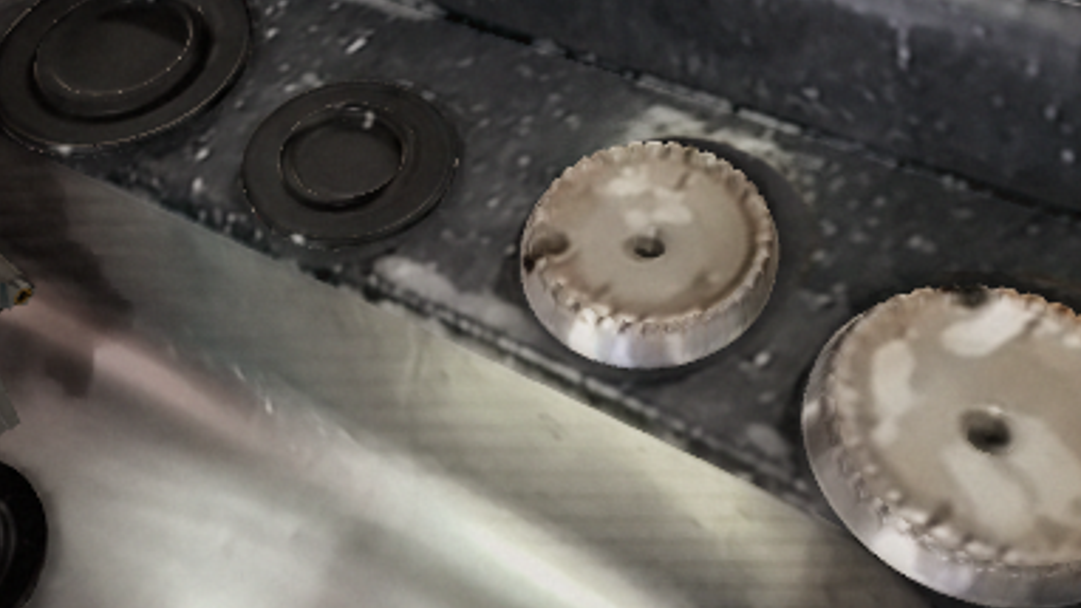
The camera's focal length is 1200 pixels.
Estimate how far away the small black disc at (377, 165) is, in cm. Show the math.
Real span ~ 6.7 cm
Edge pixels: (240, 165), (454, 165)
Span in pixels = 454 - 240 = 214 px
Distance from the camera = focal length * real span / span in pixels = 1200 * 6.7 / 214 = 37.6 cm
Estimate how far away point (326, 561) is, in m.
0.428
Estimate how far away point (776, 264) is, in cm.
32.3
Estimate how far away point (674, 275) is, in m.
0.325
